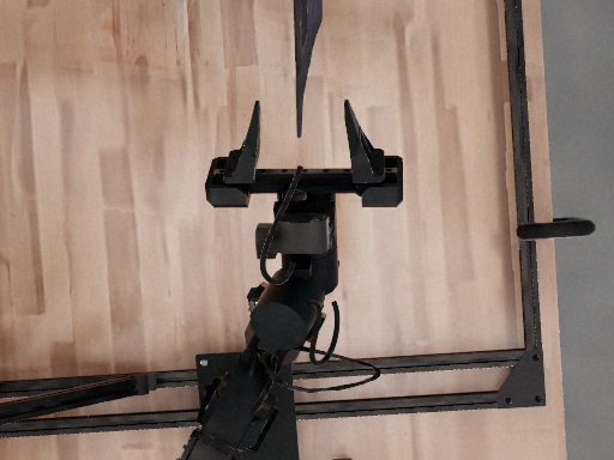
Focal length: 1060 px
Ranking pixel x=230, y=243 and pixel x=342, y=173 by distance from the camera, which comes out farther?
pixel x=230, y=243
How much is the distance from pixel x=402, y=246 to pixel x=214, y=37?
~0.37 m
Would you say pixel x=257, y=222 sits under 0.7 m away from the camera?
no
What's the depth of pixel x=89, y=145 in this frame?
~1.40 m
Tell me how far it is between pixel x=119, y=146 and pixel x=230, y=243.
~0.20 m
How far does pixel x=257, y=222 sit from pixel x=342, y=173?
~0.40 m
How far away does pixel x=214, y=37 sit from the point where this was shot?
~1.38 m
